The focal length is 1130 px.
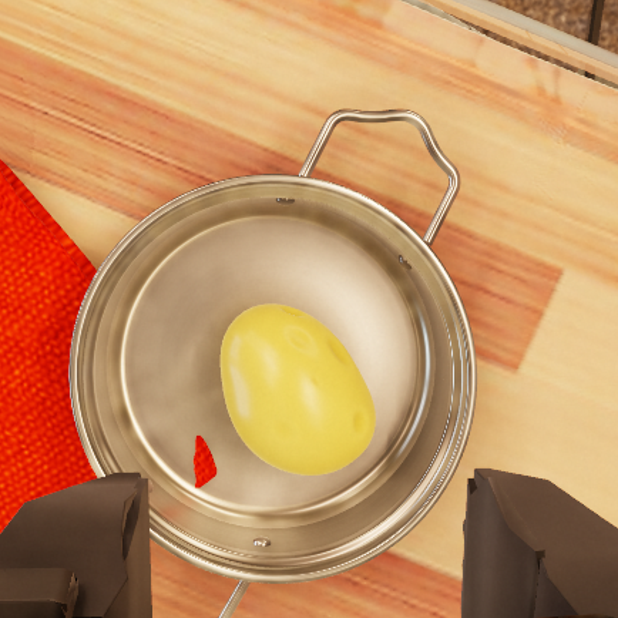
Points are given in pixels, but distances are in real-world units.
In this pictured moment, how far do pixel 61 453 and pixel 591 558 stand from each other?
202mm

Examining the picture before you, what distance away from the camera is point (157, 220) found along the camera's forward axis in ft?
0.860

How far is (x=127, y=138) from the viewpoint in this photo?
0.294m

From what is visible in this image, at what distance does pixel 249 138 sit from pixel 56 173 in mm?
51

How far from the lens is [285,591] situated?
31.2cm

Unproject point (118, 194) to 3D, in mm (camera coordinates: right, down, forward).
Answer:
(-50, -30, 296)

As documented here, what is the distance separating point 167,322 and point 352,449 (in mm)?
60

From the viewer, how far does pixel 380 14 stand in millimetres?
290

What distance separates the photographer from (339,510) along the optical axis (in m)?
0.298

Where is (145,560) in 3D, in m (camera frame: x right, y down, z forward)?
(-0.022, 0.034, 0.151)

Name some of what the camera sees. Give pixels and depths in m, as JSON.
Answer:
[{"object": "potato", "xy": [304, 397], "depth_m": 0.265}]

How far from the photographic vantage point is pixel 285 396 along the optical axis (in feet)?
0.868

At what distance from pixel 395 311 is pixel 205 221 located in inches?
2.15

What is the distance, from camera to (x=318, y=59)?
0.957ft

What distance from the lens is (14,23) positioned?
29.0 centimetres
